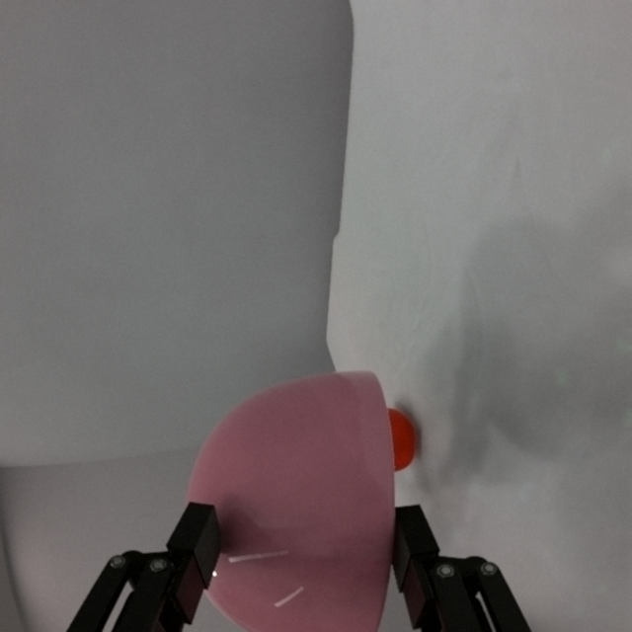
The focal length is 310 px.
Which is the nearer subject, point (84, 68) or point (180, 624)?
point (180, 624)

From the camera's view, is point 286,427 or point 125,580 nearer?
point 125,580

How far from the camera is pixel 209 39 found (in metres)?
0.220

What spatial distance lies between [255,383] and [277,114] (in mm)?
874

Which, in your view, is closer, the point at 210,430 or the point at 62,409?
the point at 62,409

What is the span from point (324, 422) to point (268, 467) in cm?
2.3

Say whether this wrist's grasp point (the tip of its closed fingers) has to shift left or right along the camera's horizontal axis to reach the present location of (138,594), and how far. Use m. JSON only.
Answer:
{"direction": "left", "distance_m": 0.034}

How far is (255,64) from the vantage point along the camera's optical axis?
260 millimetres

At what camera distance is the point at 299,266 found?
23.04 inches

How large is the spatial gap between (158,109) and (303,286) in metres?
0.442

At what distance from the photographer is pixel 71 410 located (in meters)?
0.848

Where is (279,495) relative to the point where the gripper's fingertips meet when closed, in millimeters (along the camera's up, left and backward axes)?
(12, 7, -4)

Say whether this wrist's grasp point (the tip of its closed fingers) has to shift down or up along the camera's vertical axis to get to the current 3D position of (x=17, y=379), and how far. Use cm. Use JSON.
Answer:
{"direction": "down", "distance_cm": 11.8}

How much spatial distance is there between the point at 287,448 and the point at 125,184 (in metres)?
0.400

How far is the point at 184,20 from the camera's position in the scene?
19.2cm

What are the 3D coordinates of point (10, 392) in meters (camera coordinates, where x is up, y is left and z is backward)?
(-0.241, 0.962, -0.634)

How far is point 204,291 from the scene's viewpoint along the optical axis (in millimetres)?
567

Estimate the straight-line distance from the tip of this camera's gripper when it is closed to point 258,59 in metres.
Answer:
0.389

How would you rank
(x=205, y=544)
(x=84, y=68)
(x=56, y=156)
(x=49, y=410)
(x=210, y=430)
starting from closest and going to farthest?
(x=205, y=544), (x=84, y=68), (x=56, y=156), (x=49, y=410), (x=210, y=430)

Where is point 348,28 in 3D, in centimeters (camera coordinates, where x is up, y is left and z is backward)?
(31.6, -3.5, -24.2)

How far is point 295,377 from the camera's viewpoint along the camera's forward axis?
1095 mm

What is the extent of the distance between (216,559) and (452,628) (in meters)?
0.067

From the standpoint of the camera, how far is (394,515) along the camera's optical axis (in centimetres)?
7.1

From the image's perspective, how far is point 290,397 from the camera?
113 millimetres

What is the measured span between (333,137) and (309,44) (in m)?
0.135

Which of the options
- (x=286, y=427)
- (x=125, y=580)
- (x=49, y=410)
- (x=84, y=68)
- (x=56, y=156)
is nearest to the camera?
(x=125, y=580)

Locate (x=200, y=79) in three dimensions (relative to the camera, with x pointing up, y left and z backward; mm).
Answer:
(255, 124, -256)
